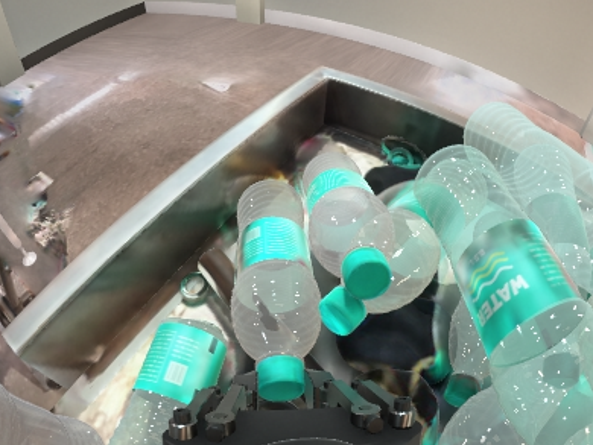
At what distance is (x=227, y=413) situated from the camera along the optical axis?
0.109m

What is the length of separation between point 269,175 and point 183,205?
6.17 inches

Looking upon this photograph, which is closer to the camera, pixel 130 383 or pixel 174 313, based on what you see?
pixel 130 383

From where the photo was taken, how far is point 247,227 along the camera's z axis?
29.4 centimetres

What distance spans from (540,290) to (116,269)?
11.55 inches

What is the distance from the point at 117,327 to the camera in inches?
11.09

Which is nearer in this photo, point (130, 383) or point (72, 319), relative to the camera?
point (72, 319)

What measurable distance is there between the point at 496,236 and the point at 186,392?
0.226 m

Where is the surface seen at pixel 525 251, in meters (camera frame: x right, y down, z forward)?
(0.136, 0.014, 0.178)

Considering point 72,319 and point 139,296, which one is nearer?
point 72,319

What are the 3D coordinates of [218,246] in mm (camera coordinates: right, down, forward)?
(-82, 25, 361)

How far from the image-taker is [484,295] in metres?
0.187

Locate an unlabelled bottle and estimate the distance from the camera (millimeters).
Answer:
[2,430], 102 millimeters

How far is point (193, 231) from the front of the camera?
0.336 metres

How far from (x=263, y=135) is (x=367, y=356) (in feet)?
0.823

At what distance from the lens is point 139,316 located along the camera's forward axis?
0.985 ft

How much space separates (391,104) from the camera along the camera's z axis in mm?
443

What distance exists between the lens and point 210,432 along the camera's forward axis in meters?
0.097
